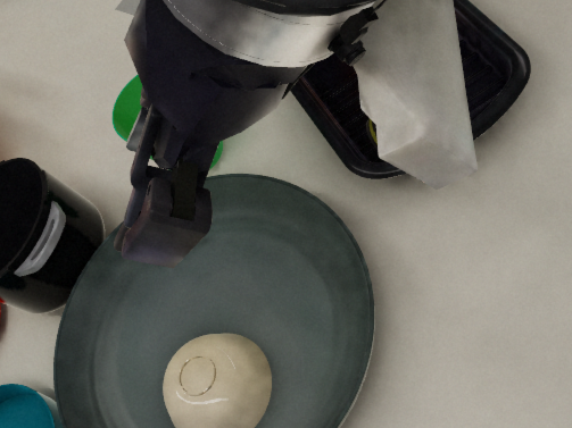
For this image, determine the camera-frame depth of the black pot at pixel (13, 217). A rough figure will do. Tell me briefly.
Around 63 centimetres.
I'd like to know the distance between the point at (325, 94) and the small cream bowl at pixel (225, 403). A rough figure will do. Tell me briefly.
About 27 centimetres apart.
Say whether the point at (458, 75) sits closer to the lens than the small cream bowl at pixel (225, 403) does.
Yes
